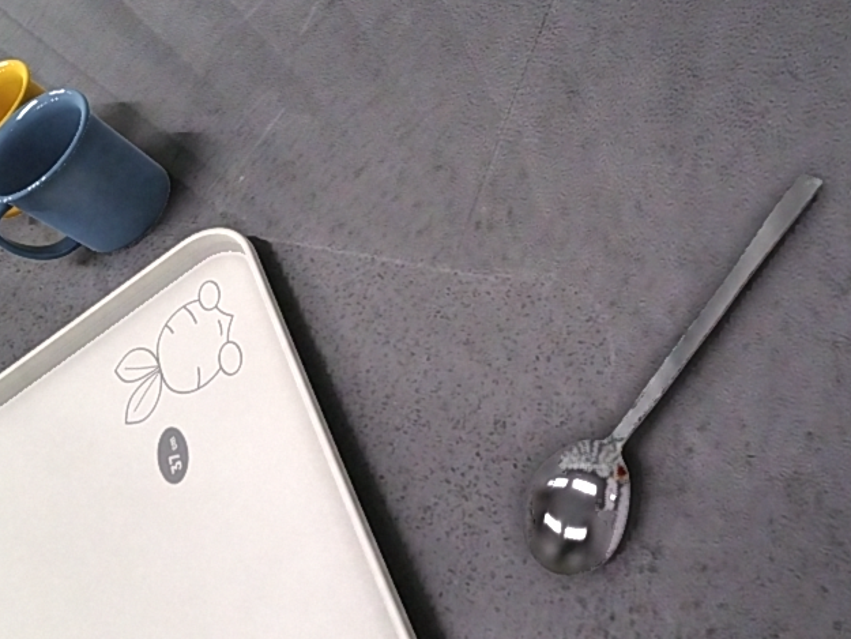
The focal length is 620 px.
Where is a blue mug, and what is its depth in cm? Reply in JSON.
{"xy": [48, 156], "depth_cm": 36.8}
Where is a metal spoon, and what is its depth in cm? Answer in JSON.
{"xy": [591, 526], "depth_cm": 20.8}
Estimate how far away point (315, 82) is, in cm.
38.1
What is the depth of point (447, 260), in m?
0.291
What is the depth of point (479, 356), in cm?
26.4
